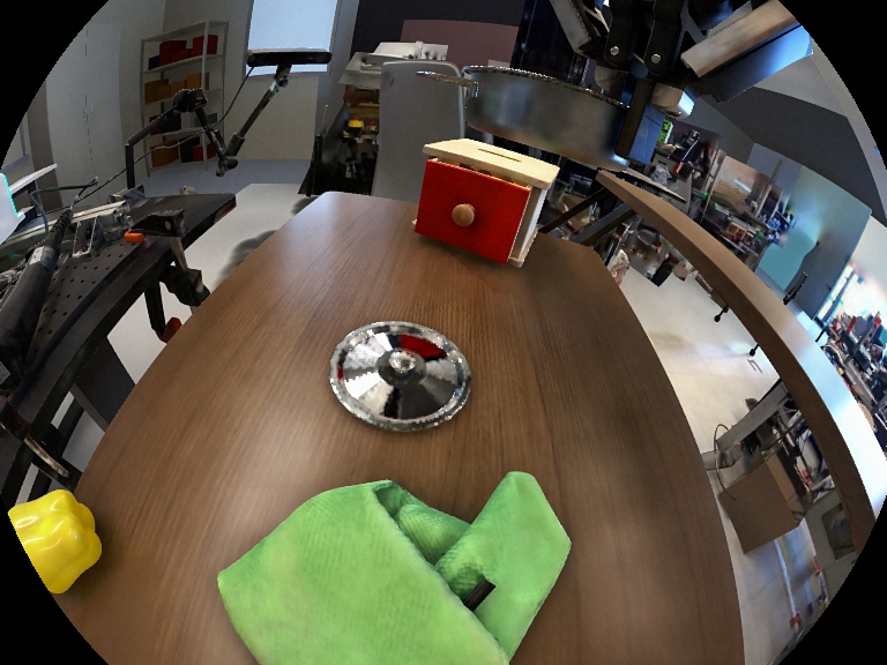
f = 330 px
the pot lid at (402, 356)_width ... 0.096 m
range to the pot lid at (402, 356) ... 0.215 m
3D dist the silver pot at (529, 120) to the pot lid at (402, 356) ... 0.159 m
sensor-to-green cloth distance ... 0.098 m
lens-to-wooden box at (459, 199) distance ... 0.328 m
